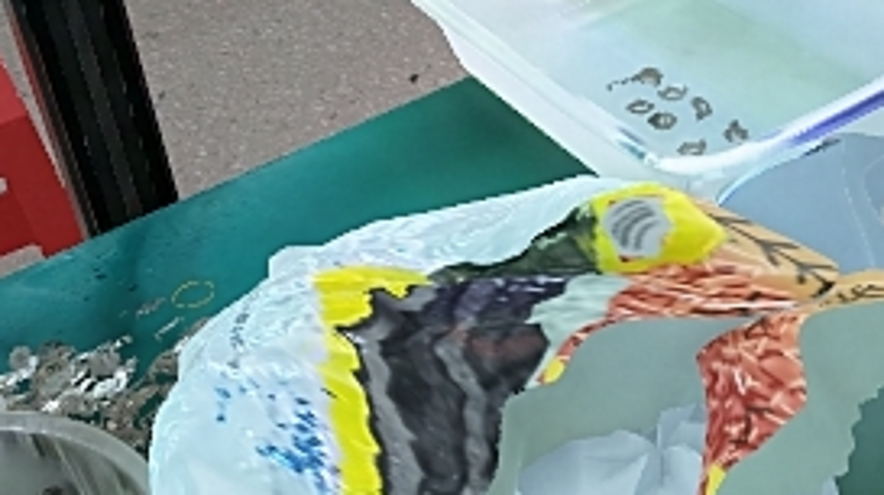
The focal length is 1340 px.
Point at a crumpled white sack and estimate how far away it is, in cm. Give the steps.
Position in the image: (701, 331)
Opposite edges: (172, 390), (852, 423)
Size in the image = √((852 - 172)² + (423 - 390)²) = 681 px
Physical size ≈ 33.1 cm
Distance = focal length · physical size / size in the image = 1340 · 33.1 / 681 = 65.1 cm
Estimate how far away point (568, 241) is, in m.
0.716
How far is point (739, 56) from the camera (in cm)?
105.5
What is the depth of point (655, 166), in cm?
82.2
